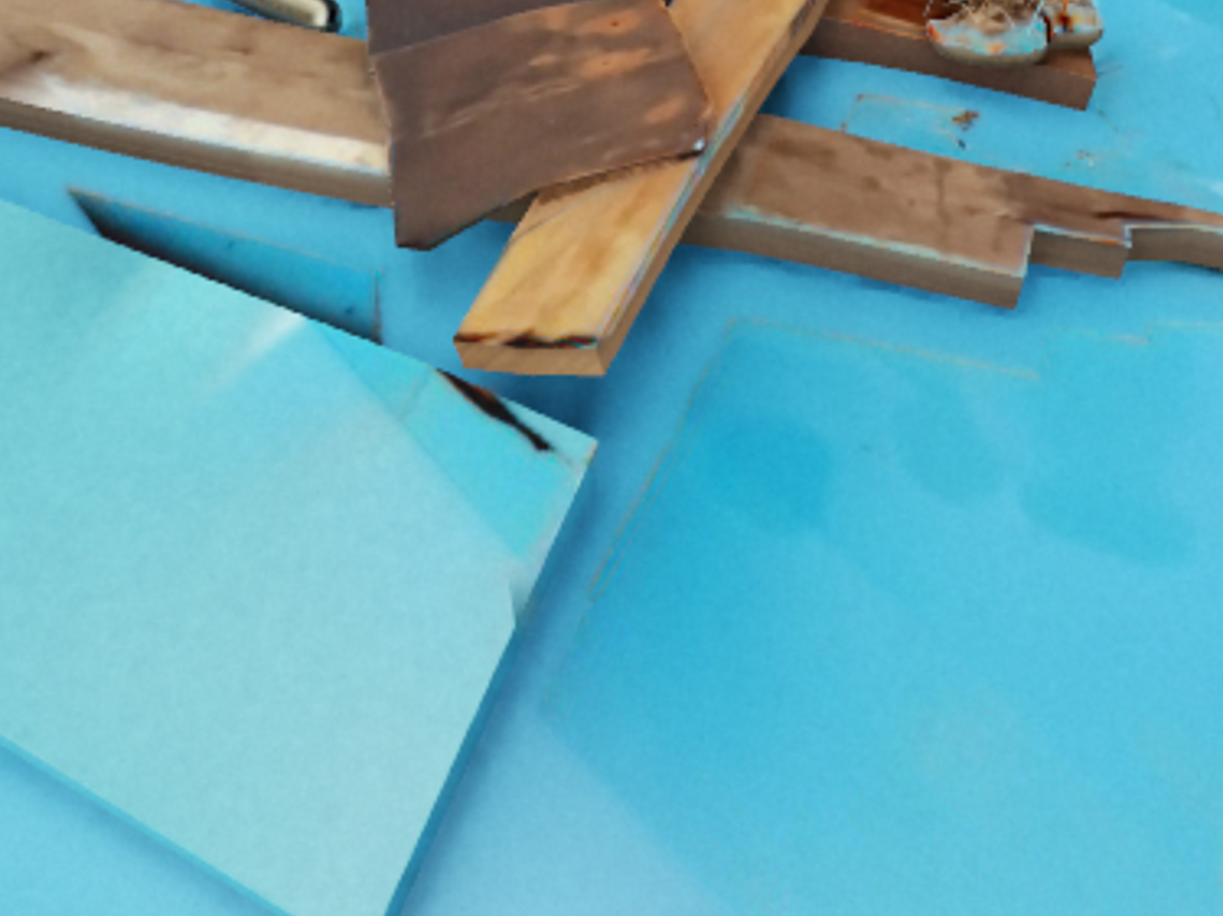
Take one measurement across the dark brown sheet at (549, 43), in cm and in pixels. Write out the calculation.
Actual span: about 13.5 cm
Opposite edges: (379, 94), (667, 9)
Apparent span = sqrt((667 - 379)^2 + (94 - 9)^2) = 300 px
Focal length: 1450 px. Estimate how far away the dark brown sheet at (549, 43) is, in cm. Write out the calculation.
Distance = focal length * actual span / apparent span = 1450 * 13.5 / 300 = 65.2 cm
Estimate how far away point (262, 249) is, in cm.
63.6
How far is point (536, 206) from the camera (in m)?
0.60
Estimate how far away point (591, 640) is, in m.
0.53
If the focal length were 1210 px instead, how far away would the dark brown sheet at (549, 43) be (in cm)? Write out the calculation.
Distance = focal length * actual span / apparent span = 1210 * 13.5 / 300 = 54.5 cm
